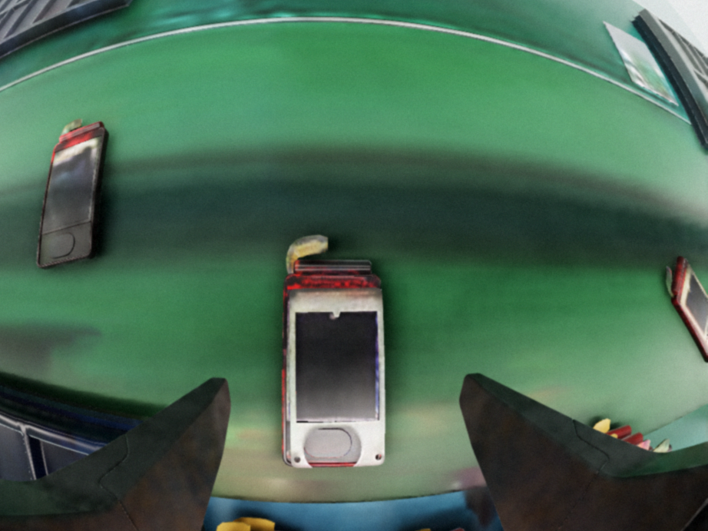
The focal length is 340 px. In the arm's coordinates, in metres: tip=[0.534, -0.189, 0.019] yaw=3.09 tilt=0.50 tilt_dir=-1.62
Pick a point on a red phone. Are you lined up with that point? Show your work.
Red phone: at (694, 302)
Spot straight below the gripper: (332, 374)
Offset right in the image: about 0.352 m
Offset up in the image: about 0.029 m
Image right, in the arm's axes = (cos(yaw), sin(yaw)) = (cos(3.09), sin(3.09)) = (-0.999, 0.052)
Image up, in the arm's axes = (-sin(yaw), cos(yaw)) = (-0.052, -0.999)
Move = offset right * image right + offset up * image up = 0.352 * (-0.999, 0.052) + 0.029 * (-0.052, -0.999) = (-0.353, -0.011) m
Target = tip + move = (0.534, -0.189) + (-0.353, -0.011) = (0.181, -0.200) m
Distance to move = sqrt((-0.353)^2 + (-0.011)^2) = 0.353 m
Lined up (within 0.02 m)? 0.353 >= 0.02, so no
